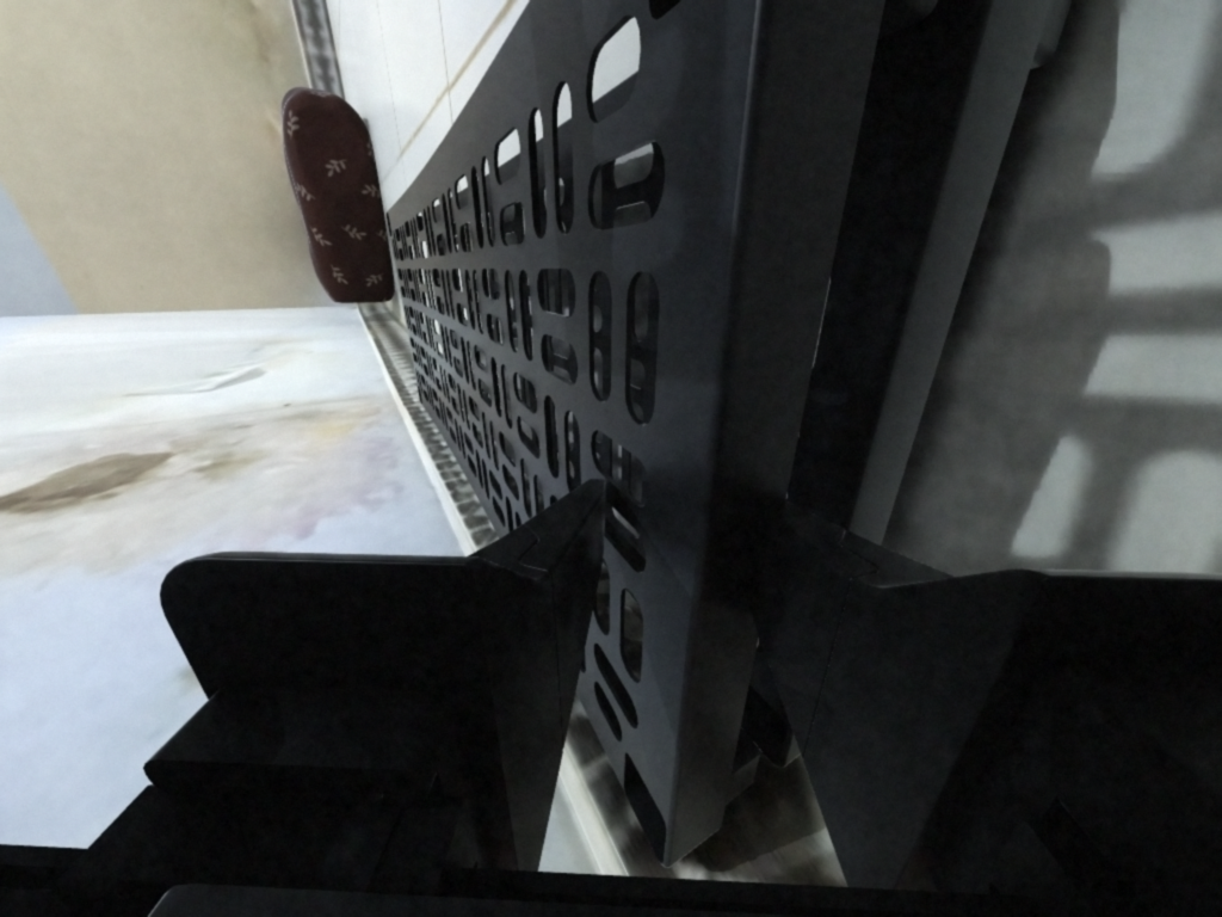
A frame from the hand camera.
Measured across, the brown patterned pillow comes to 20.5 cm.
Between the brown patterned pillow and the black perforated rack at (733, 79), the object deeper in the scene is the brown patterned pillow.
